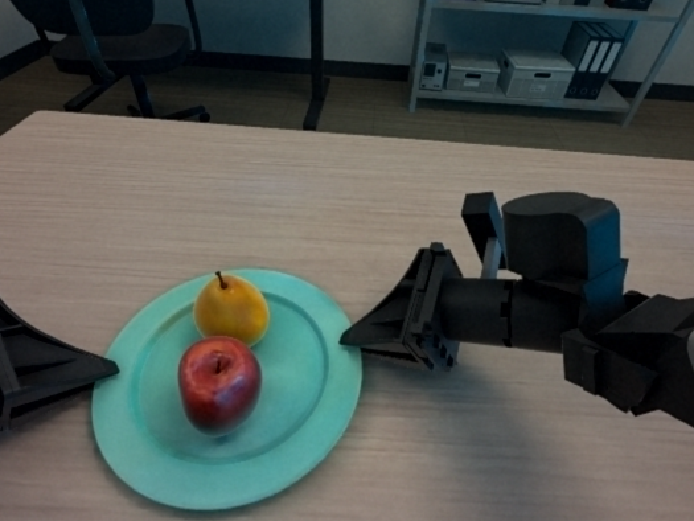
shallower of the yellow pear at (238, 302) and the red apple at (221, 401) ... the red apple
distance between the red apple at (221, 401) and the yellow pear at (238, 302) ... 8.9 centimetres
estimated 3D distance, the spot at (658, 496) to the spot at (118, 12) ... 176.2 centimetres
camera-to-spot at (74, 253) distance ... 48.9 centimetres
depth gap the spot at (118, 12) vs the spot at (685, 479) ... 99.5 centimetres
distance camera to the spot at (658, 496) ... 32.8 centimetres
